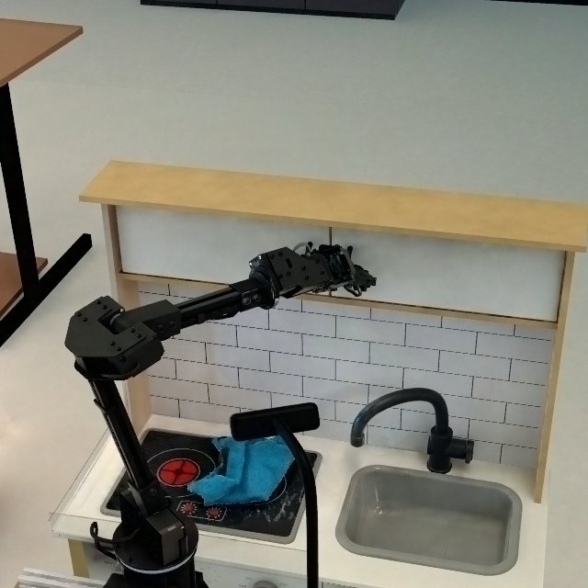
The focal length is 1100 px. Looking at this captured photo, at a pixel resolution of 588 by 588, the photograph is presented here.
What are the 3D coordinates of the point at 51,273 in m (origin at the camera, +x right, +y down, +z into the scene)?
(-0.677, -0.058, 3.076)

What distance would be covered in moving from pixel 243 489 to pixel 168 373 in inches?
9.46

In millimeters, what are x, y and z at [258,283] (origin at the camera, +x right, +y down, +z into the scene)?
(-39, -12, 1205)

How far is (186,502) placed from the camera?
5.088ft

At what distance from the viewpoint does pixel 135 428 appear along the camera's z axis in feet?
5.478

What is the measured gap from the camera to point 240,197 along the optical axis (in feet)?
4.634

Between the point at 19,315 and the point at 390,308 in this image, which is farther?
the point at 19,315

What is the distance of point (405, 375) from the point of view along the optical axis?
1.579 metres

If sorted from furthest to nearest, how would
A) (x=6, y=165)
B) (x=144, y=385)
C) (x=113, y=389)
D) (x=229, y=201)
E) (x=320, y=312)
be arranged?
(x=6, y=165)
(x=144, y=385)
(x=320, y=312)
(x=229, y=201)
(x=113, y=389)

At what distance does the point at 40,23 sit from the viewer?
274.4 centimetres

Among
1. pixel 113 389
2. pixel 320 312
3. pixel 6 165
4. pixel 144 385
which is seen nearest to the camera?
pixel 113 389

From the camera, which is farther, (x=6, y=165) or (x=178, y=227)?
(x=6, y=165)

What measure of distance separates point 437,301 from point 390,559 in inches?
13.70

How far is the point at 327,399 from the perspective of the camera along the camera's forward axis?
1635 mm

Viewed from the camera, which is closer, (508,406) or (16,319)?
(508,406)

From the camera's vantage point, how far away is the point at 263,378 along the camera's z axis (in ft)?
5.391

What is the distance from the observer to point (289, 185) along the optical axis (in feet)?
4.727

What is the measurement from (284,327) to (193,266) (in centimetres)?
17.6

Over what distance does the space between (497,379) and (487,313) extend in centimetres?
15.6

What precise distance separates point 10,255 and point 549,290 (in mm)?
2114

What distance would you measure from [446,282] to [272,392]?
37.0 cm

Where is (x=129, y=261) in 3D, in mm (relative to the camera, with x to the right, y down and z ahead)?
(-227, -45, 1515)

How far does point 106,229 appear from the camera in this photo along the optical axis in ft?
4.868
